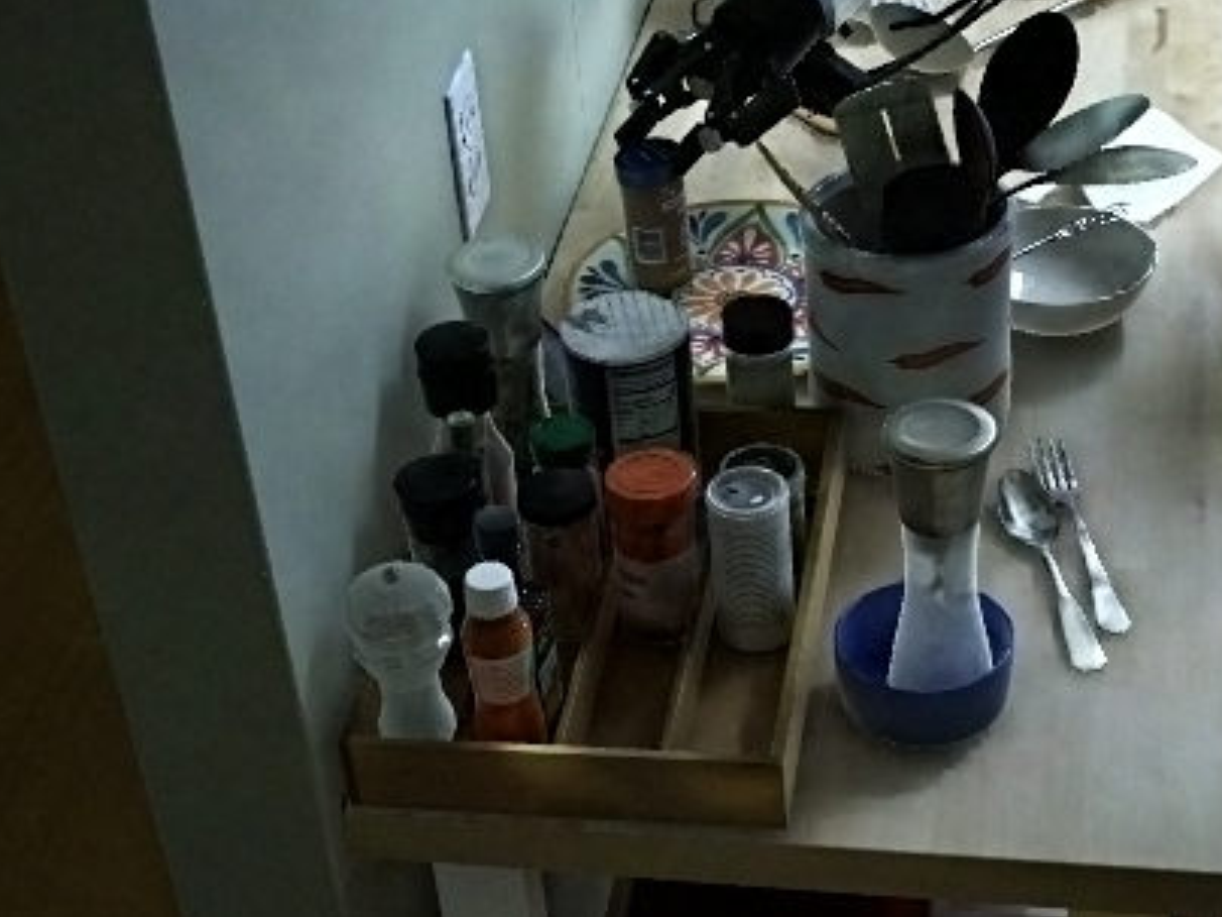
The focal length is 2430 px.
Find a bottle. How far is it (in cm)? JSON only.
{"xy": [506, 691], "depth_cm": 140.3}
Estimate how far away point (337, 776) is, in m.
1.464
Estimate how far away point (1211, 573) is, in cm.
156.2
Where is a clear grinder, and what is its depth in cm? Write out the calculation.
Position in the image: (397, 634)
Edges: (354, 652), (447, 650)
Apparent size = √((447 − 354)² + (652 − 650)²) = 93 px
Physical size ≈ 5.4 cm
Distance from the camera = focal length × physical size ÷ apparent size = 2430 × 5.4 ÷ 93 = 141.1 cm
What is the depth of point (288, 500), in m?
1.351
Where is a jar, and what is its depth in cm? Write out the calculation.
Position in the image: (663, 603)
Edges: (648, 451), (656, 644)
Apparent size = √((656 − 648)² + (644 − 451)²) = 193 px
Physical size ≈ 12.4 cm
Distance from the camera = focal length × physical size ÷ apparent size = 2430 × 12.4 ÷ 193 = 156.1 cm
